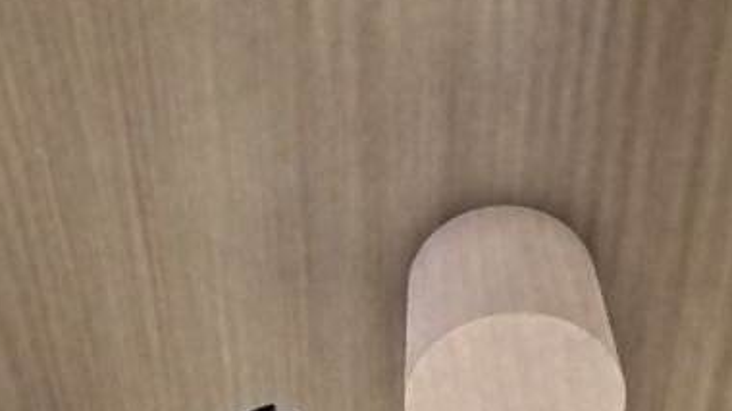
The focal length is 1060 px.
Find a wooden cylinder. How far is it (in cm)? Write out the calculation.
Position in the image: (522, 328)
Edge pixels: (406, 348), (615, 348)
Size in pixels = 615 - 406 = 209 px
True size ≈ 2.7 cm
Depth = focal length × true size / size in pixels = 1060 × 2.7 / 209 = 13.7 cm
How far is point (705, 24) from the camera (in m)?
0.14
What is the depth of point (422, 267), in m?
0.15
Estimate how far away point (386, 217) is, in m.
0.16
